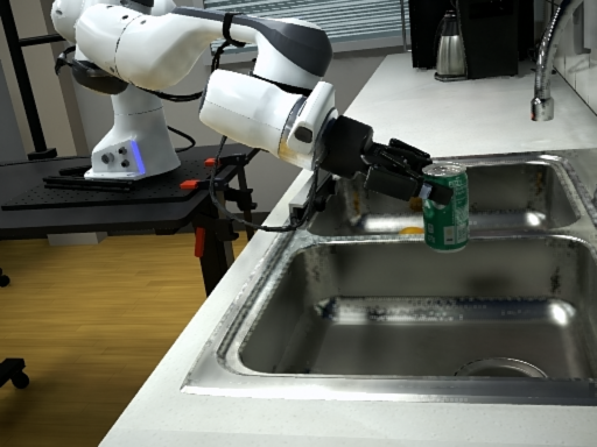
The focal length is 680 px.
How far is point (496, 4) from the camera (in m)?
2.101
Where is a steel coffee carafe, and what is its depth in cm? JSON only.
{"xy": [443, 37], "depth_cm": 224.2}
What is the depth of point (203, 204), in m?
1.429
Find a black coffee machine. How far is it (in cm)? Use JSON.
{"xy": [485, 44], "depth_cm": 215.2}
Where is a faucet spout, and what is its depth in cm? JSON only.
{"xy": [546, 51], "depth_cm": 73.8}
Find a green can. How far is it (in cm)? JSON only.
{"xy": [455, 228], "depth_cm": 85.1}
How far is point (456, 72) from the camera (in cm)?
223.6
